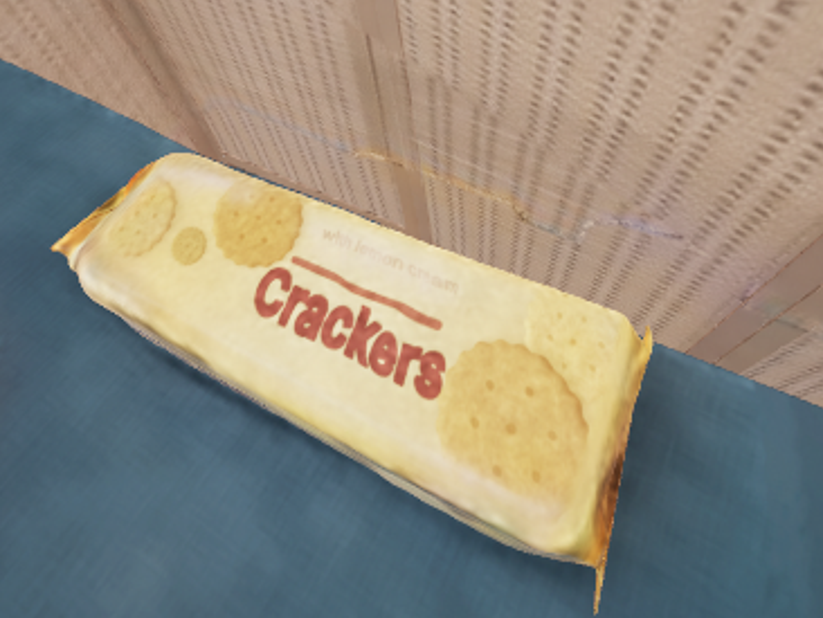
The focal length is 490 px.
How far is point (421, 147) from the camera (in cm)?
72.1
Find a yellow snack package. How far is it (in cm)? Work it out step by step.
Location: (214, 255)
Edge pixels: (137, 173), (622, 470)
Size in pixels = sqrt((622 - 137)^2 + (470 - 173)^2) = 569 px
Real size: about 17.5 cm
Depth = focal length * real size / size in pixels = 490 * 17.5 / 569 = 15.1 cm
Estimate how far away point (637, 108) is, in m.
0.44
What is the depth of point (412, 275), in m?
0.14
